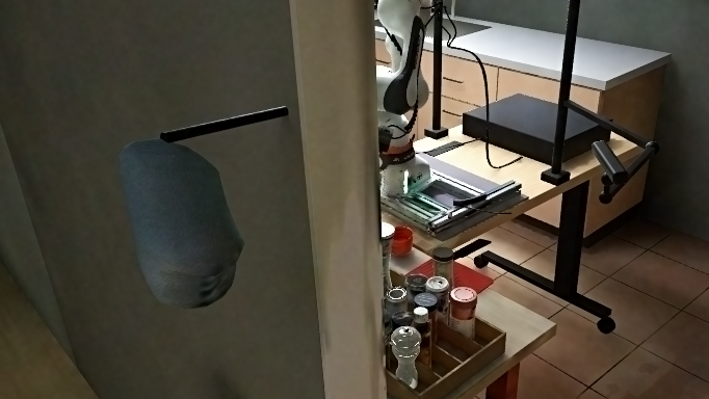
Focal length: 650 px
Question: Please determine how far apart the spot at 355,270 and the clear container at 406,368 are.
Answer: 1.4 ft.

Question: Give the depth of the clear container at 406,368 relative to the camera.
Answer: 4.1 ft.

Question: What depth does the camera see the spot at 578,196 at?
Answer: 8.7 ft.

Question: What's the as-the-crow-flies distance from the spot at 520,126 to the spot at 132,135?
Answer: 5.1 ft.

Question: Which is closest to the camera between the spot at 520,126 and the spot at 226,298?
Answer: The spot at 226,298.

